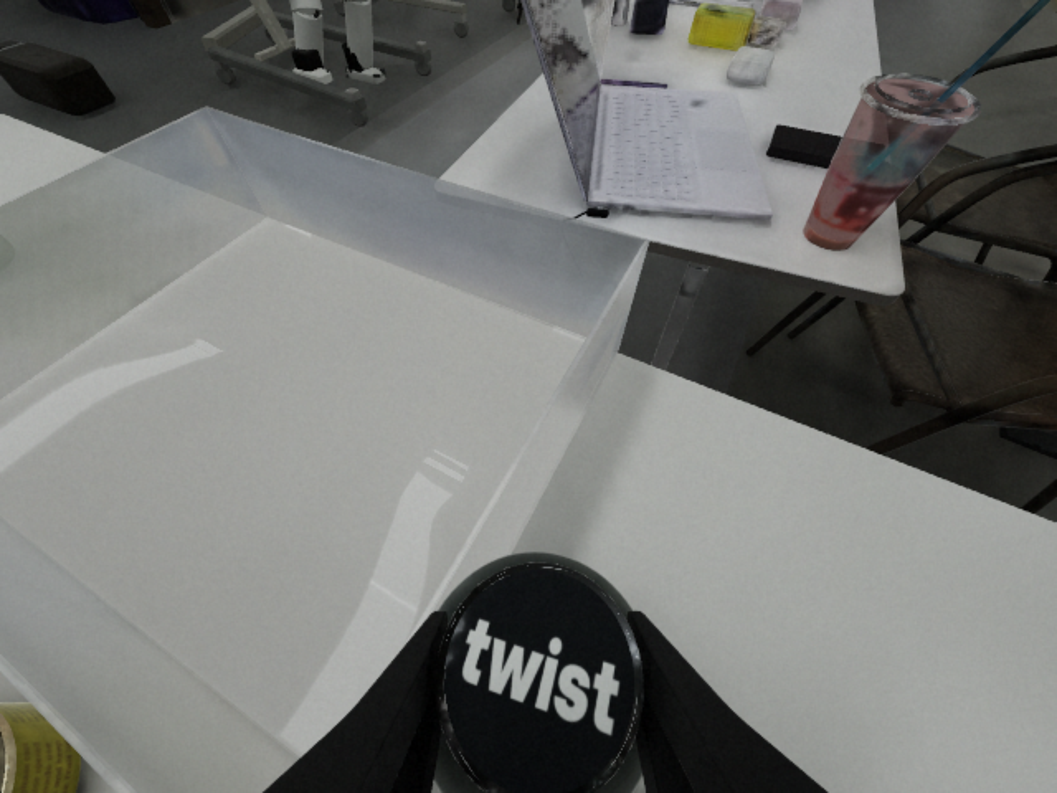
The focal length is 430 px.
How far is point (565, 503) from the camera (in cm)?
23.2
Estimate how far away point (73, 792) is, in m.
0.164
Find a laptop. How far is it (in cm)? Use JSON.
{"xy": [648, 141], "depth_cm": 64.3}
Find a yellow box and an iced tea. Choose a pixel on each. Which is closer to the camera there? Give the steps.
Yellow box: at (717, 27), depth ≈ 86.1 cm
Iced tea: at (891, 142), depth ≈ 41.0 cm
Depths: 41.0 < 86.1
Answer: iced tea
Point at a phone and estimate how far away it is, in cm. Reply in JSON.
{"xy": [801, 152], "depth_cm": 62.2}
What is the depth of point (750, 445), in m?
0.251
